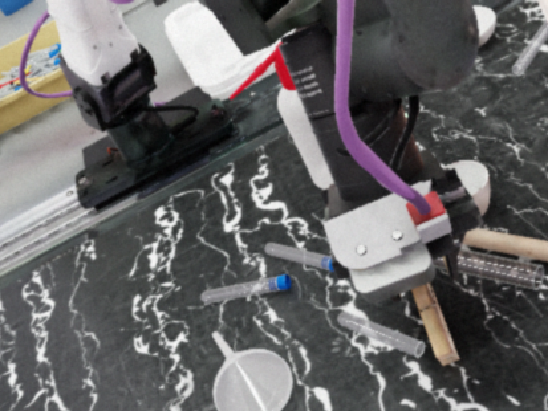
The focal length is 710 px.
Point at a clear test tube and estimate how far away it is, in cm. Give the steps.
Position in the image: (376, 330)
Endpoints: (338, 317), (424, 351)
Apparent span = sqrt((424 - 338)^2 + (351 - 317)^2) = 92 px
Physical span ≈ 7.3 cm
Depth = focal length * physical span / apparent span = 710 * 7.3 / 92 = 56.3 cm
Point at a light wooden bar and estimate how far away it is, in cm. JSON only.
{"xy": [422, 298], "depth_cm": 51.5}
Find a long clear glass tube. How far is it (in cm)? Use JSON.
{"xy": [531, 279], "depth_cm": 50.1}
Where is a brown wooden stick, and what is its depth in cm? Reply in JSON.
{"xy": [516, 247], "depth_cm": 52.9}
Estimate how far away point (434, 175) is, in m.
0.420
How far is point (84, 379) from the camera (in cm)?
63.7
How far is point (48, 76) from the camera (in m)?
1.030
